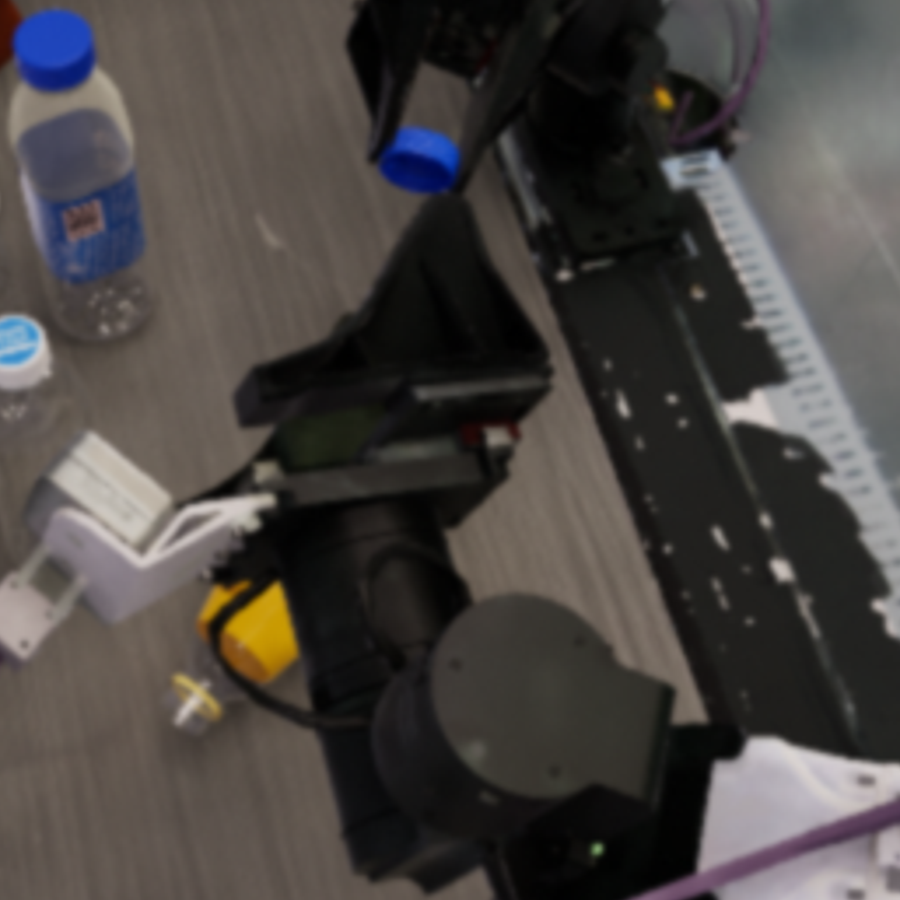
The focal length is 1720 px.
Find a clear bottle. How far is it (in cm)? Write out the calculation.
Position in the image: (78, 169)
Endpoints: (28, 209), (135, 184)
Apparent size = √((135 − 28)² + (209 − 184)²) = 110 px
Physical size ≈ 5.9 cm
Distance = focal length × physical size / apparent size = 1720 × 5.9 / 110 = 92.3 cm
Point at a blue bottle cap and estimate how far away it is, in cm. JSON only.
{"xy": [425, 162], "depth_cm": 70.4}
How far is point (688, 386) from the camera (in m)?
0.980
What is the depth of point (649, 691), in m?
0.471
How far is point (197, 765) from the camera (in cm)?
86.8
